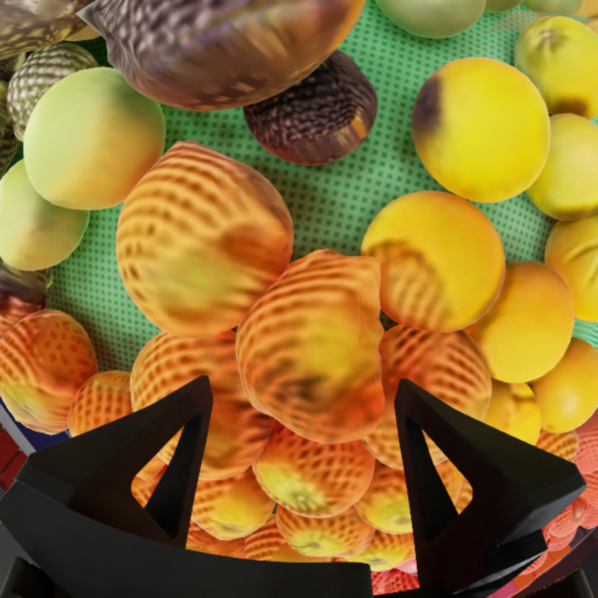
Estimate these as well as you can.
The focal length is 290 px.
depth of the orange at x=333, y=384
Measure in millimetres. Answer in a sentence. I'd estimate 106mm.
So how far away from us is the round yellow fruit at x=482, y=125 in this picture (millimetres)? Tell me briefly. Estimated at 90mm.
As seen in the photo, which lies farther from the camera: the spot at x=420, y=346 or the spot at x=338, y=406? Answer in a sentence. I'd go with the spot at x=420, y=346.
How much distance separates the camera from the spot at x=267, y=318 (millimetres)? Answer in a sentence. It's about 108mm away.
